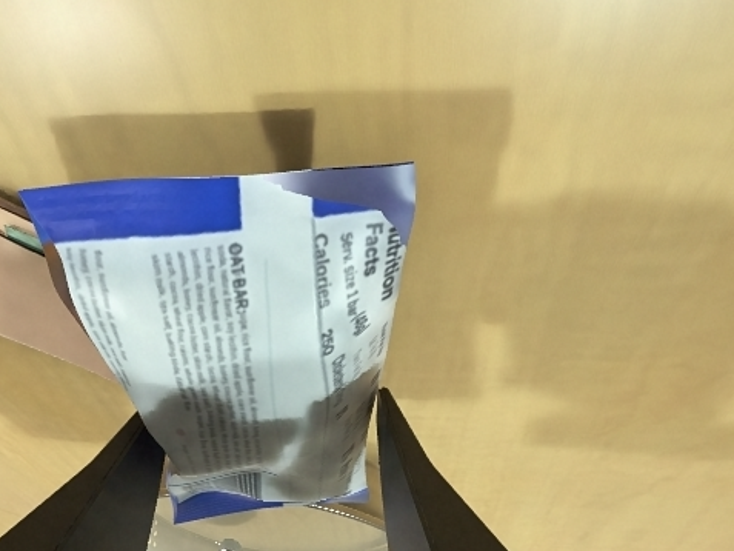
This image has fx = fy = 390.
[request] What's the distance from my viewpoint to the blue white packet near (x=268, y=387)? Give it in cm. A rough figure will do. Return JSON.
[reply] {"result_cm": 8}
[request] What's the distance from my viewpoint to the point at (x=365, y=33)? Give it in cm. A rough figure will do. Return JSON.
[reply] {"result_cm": 9}
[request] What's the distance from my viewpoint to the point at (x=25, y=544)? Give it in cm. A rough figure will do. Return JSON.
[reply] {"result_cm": 7}
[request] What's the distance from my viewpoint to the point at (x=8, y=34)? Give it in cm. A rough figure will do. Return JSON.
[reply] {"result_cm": 9}
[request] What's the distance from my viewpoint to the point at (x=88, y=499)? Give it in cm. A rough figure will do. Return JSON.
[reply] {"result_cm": 7}
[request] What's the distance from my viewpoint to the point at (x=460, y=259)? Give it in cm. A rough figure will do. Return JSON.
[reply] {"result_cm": 14}
